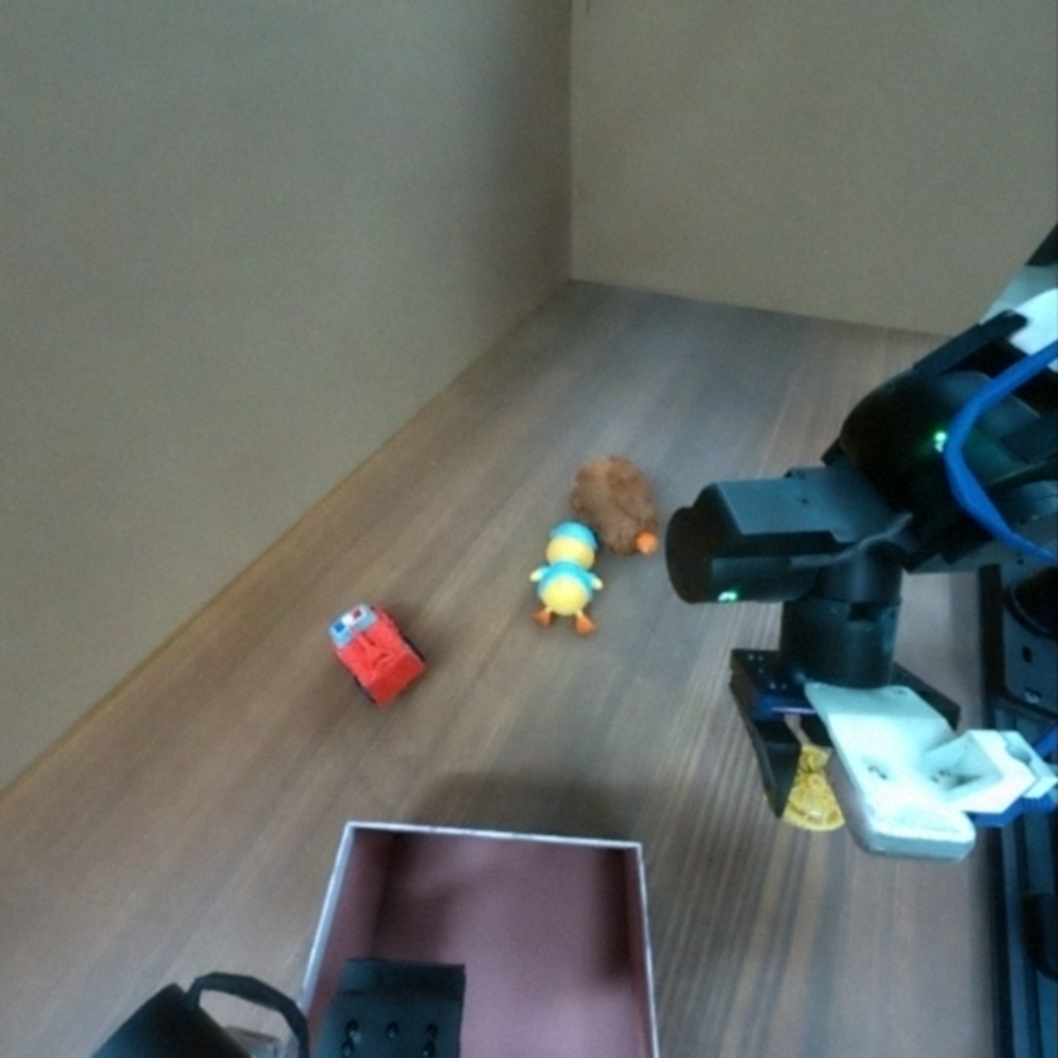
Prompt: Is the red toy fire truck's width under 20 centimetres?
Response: Yes

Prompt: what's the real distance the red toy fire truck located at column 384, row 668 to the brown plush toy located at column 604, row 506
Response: 27.1 centimetres

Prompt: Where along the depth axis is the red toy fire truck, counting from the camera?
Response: 36.3 centimetres

